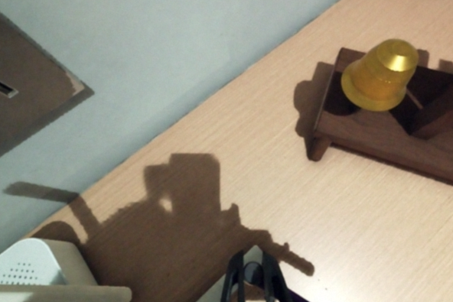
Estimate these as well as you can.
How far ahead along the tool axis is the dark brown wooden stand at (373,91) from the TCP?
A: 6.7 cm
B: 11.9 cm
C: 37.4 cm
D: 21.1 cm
A
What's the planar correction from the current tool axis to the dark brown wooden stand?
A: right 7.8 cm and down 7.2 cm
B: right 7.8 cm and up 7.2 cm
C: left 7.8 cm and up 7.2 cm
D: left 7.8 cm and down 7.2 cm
B
